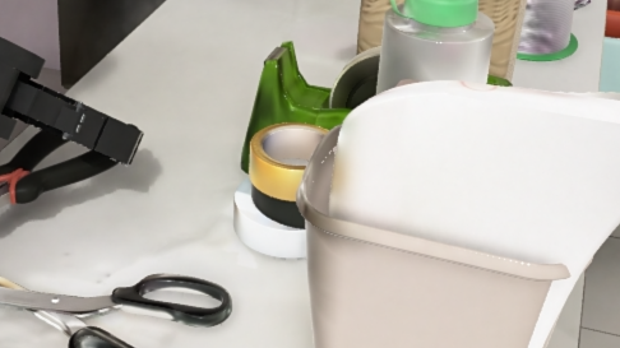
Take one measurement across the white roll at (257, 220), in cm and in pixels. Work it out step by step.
Actual size ≈ 6.3 cm
Opposite edges: (233, 198), (297, 257)
Size in the image = √((297 − 233)² + (257 − 198)²) = 87 px
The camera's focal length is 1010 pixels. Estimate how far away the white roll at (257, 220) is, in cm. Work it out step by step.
Depth = focal length × actual size / size in the image = 1010 × 6.3 / 87 = 73.1 cm
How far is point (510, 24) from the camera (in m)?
0.785
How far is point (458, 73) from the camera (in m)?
0.621
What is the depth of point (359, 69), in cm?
75.3
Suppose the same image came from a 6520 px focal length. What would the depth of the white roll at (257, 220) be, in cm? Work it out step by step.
Depth = focal length × actual size / size in the image = 6520 × 6.3 / 87 = 472.1 cm
